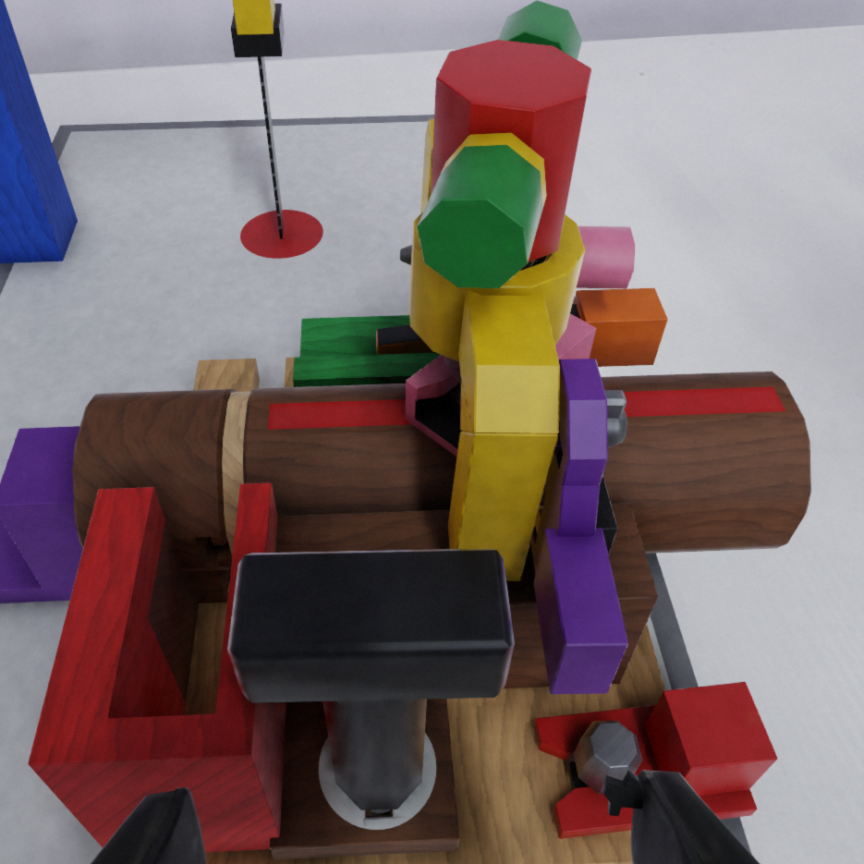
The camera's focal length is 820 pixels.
> What's the along-axis gap between the gripper tips and the black rectangular block located at x=328, y=649 (cm)? A rough figure will do.
3
> I need to line up with the black rectangular block located at x=328, y=649. How far sideways (cm)? A rough figure will do. Count right as positive.
-1
> I need to know whether the purple bracket located at x=566, y=578 is less than 10 centimeters from the hand's fingertips. Return a boolean.
True
> Which one's closer to the fingers, the spot at x=426, y=590 or the spot at x=548, y=511?
spot at x=426, y=590
